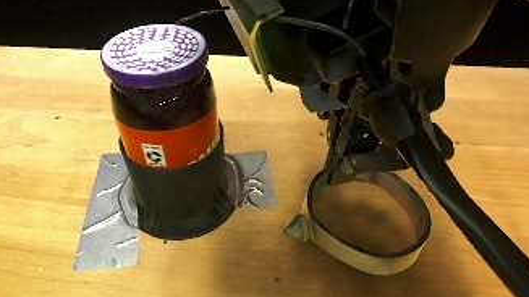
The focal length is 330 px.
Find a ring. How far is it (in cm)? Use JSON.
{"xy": [364, 260], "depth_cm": 21.3}
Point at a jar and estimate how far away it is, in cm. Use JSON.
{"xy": [157, 134], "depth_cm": 20.6}
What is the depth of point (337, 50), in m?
0.071
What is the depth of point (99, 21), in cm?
72.1
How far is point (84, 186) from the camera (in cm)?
30.7
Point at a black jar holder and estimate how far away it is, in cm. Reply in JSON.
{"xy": [120, 212], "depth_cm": 28.5}
